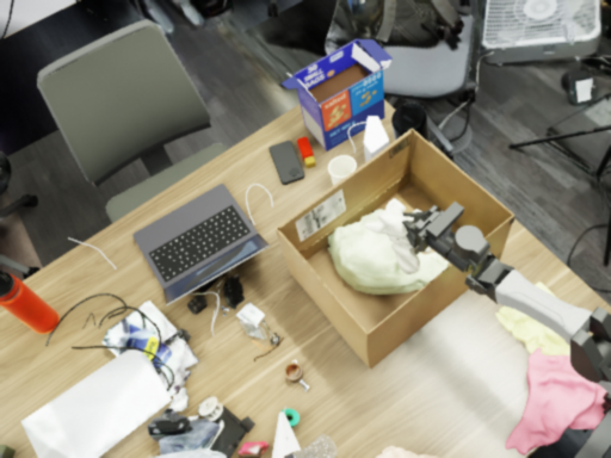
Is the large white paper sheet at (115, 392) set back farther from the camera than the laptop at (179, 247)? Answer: no
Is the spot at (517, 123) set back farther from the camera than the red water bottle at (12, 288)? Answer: yes
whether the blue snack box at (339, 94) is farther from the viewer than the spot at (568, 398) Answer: yes
